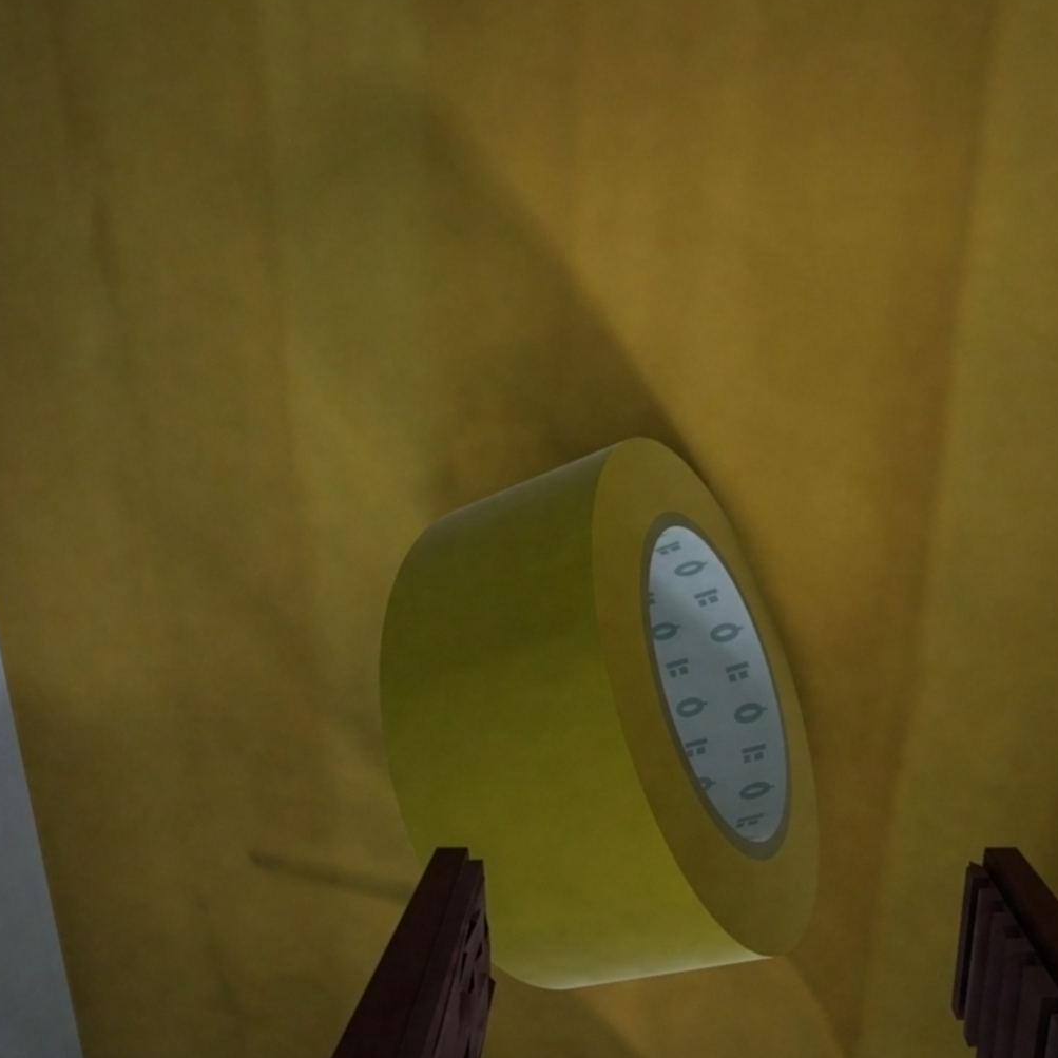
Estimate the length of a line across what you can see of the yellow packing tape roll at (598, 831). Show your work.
Actual size ≈ 10.5 cm
Edges: (529, 479), (653, 975)
Size in the image = sqrt((653 - 529)^2 + (975 - 479)^2) = 511 px
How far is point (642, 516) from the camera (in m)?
0.190
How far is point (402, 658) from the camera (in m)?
0.172
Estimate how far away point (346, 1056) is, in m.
0.073
